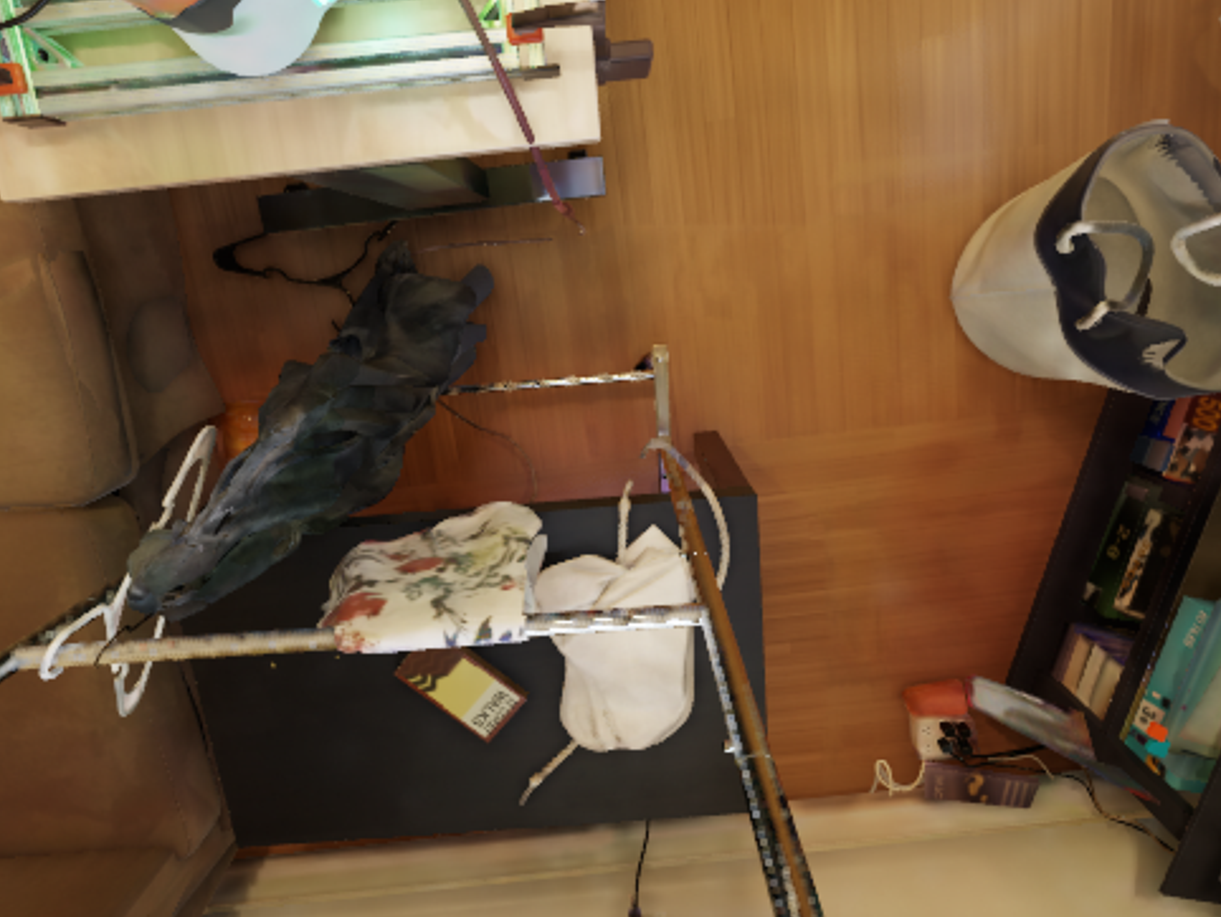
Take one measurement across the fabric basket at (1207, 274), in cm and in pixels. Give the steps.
Real size ≈ 39.9 cm
Opposite edges: (1077, 379), (1205, 142)
Size in pixels = √((1205 - 1077)² + (379 - 142)²) = 269 px
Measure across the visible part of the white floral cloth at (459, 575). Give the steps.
Real size ≈ 25.0 cm
Opposite edges: (329, 585), (539, 569)
Size in pixels = √((539 - 329)² + (585 - 569)²) = 211 px
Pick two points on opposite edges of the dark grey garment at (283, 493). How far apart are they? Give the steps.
Real size ≈ 64.1 cm
Opposite edges: (182, 617), (456, 281)
Size in pixels = √((456 - 182)² + (617 - 281)²) = 434 px
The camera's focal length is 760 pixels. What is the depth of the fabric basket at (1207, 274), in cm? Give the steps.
Depth = focal length · real size / size in pixels = 760 · 39.9 / 269 = 112.7 cm
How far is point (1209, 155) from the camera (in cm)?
103.6
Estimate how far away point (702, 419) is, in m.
1.565
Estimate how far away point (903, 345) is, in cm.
152.4
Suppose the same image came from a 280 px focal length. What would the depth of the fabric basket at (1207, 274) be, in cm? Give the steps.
Depth = focal length · real size / size in pixels = 280 · 39.9 / 269 = 41.5 cm
